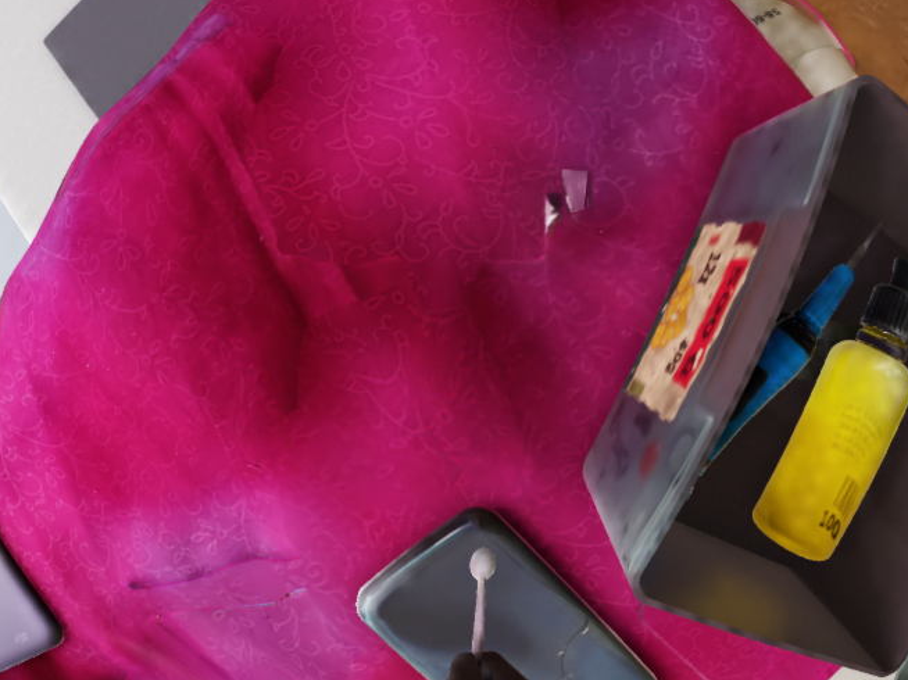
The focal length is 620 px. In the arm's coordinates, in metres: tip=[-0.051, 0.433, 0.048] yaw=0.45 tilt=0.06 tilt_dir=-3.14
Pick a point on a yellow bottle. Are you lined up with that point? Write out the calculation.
Yellow bottle: pixel (878, 393)
Where the gripper would land: (460, 474)
Error right in the picture ~ 0.133 m
Error up in the picture ~ 0.038 m
Picture right, in the arm's axes = (cos(yaw), sin(yaw)) = (cos(0.45), sin(0.45)) = (0.900, 0.435)
Picture up, in the arm's axes = (-sin(yaw), cos(yaw)) = (-0.435, 0.900)
Move = error right * picture right + error up * picture up = 0.133 * (0.900, 0.435) + 0.038 * (-0.435, 0.900) = (0.103, 0.092) m
Goal = tip + move = (-0.051, 0.433) + (0.103, 0.092) = (0.052, 0.525) m
Distance to move = sqrt(0.103**2 + 0.092**2) = 0.138 m
Lined up (within 0.02 m)? 0.138 >= 0.02, so no
